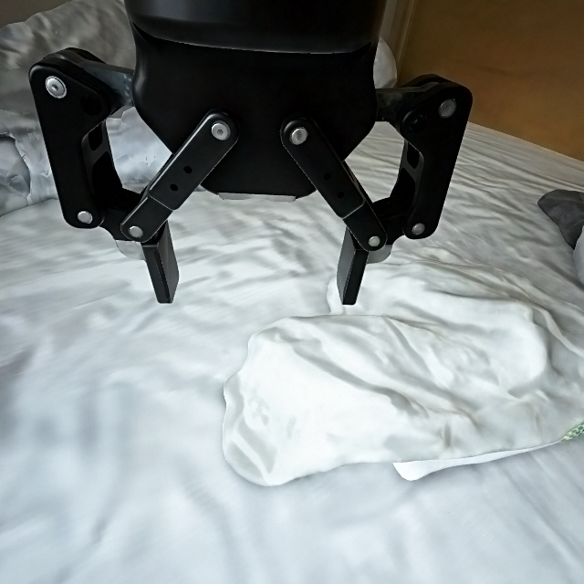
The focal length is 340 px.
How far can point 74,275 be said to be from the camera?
46.3 cm

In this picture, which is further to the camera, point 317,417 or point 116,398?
point 116,398

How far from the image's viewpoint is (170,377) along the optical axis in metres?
0.352

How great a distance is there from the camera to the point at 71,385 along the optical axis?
1.119 feet

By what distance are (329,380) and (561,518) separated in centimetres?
21.4

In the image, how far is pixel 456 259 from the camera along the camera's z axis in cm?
47.4

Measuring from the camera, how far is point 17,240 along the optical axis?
1.703ft

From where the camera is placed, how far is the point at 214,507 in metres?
0.266

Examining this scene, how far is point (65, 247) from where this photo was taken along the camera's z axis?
1.668 ft

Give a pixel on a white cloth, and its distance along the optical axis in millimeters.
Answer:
[451, 395], 286 millimeters

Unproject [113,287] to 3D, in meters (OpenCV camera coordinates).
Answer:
(-0.237, -0.005, 0.445)

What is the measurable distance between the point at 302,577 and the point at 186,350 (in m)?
0.232

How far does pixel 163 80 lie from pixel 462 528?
346 millimetres

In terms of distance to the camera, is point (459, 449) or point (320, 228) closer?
point (459, 449)

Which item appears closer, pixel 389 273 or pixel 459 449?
pixel 459 449

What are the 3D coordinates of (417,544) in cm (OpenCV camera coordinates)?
(9.6, 19.2, 25.6)

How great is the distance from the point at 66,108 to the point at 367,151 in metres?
0.839

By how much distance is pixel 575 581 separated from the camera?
0.240 metres
